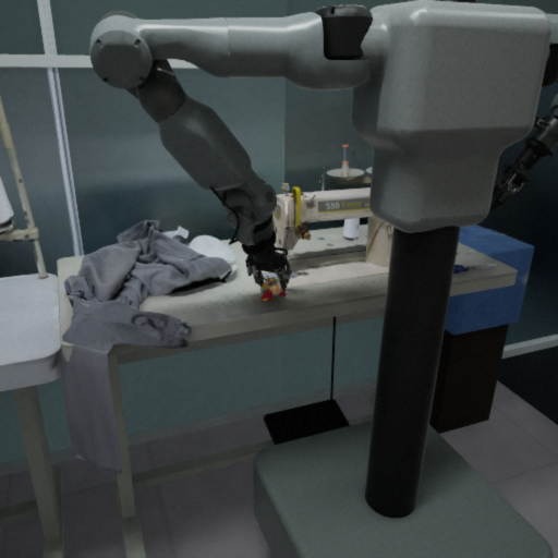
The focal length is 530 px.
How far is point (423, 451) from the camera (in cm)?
123.7
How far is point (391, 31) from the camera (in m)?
0.832
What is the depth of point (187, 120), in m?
0.865
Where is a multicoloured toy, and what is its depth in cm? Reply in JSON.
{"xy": [271, 289], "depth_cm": 124.1}
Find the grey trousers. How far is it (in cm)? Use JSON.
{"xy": [138, 254], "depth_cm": 137.2}
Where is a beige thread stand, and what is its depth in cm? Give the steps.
Pixel: (347, 178)
Edge pixels: (326, 173), (363, 173)
Size in the image = 363 - 326 = 37 px
Physical size ~ 12.1 cm
Distance = focal length * physical size / size in the image = 530 * 12.1 / 37 = 173.3 cm
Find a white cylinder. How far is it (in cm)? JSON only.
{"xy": [349, 223], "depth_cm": 167.0}
